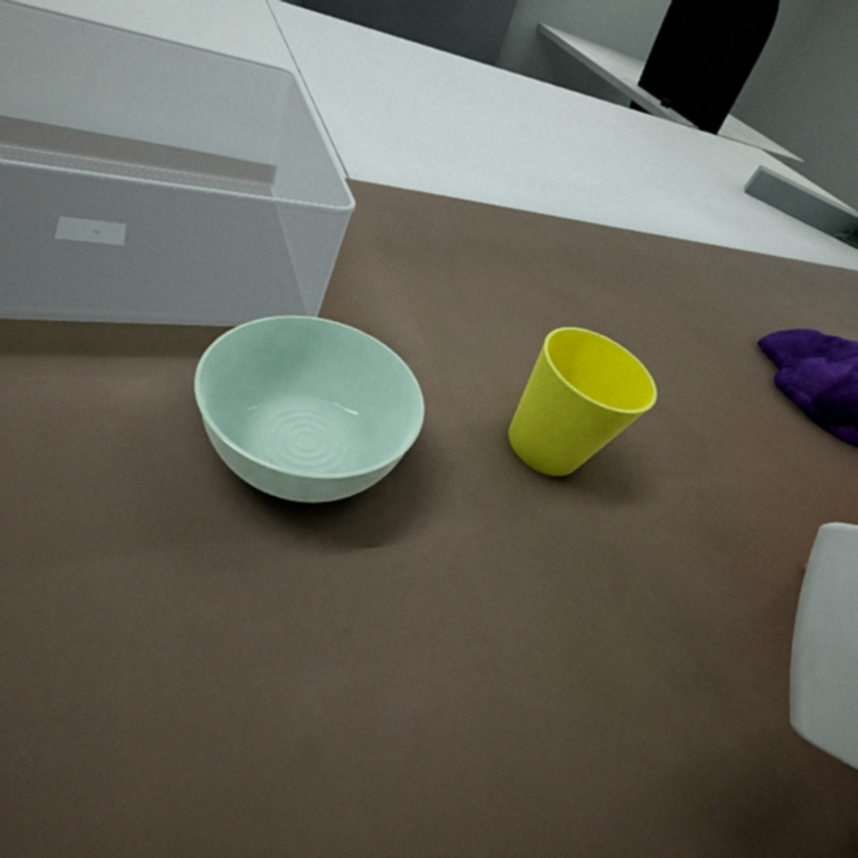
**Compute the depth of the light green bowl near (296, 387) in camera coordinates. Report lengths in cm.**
The light green bowl near (296, 387) sits about 32.4 cm away.

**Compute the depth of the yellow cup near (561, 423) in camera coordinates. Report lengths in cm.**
The yellow cup near (561, 423) sits about 31.4 cm away.

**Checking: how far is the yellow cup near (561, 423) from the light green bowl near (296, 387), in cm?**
It comes to 16.9 cm.

